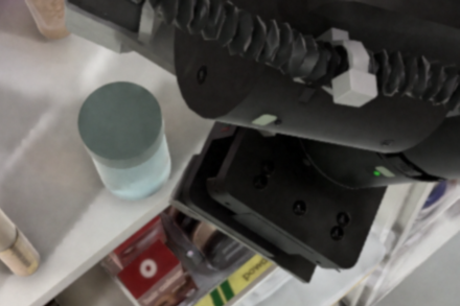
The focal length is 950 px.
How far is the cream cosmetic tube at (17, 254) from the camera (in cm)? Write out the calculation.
Physical size ≈ 1.7 cm
Edge pixels: (7, 265), (29, 243)
Apparent size = √((29 - 7)² + (265 - 243)²) = 31 px
Distance = focal length · physical size / apparent size = 950 · 1.7 / 31 = 52.1 cm
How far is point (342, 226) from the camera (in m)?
0.353
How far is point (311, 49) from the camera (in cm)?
20.5
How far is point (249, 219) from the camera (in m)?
0.348
